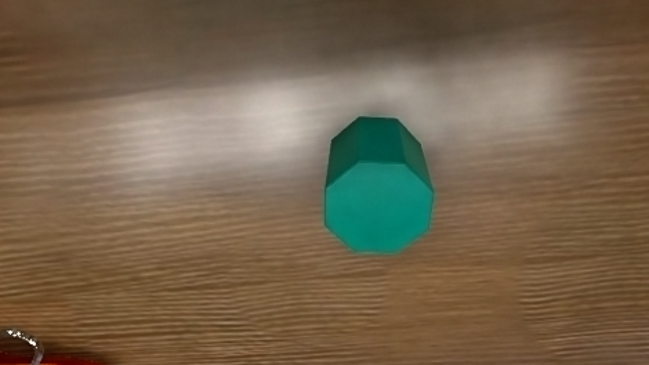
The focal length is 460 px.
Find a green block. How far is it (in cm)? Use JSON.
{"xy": [396, 198], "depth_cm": 15.7}
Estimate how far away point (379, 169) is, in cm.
15.2
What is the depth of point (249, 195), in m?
0.204
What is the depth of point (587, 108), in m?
0.185
